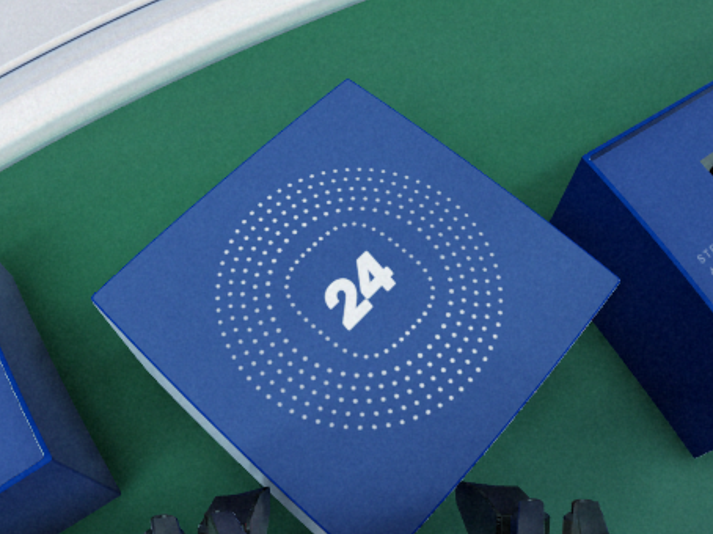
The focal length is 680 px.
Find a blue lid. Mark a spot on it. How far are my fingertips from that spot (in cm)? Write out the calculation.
Where the fingertips would meet: pixel (363, 493), depth ≈ 22.9 cm
Blue lid: pixel (440, 289), depth ≈ 21.4 cm
Ahead = object depth - fingertip depth = 21.4 - 22.9 = -1.5 cm
Right of the fingertips ≈ 2.4 cm
Down from the fingertips ≈ -6.9 cm
Total distance = sqrt(ahead^2 + right^2 + down^2) = sqrt((-1.5)^2 + 2.4^2 + (-6.9)^2) = 7.5 cm
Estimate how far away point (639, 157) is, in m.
0.243
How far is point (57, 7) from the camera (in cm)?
37.5
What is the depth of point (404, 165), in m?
0.233
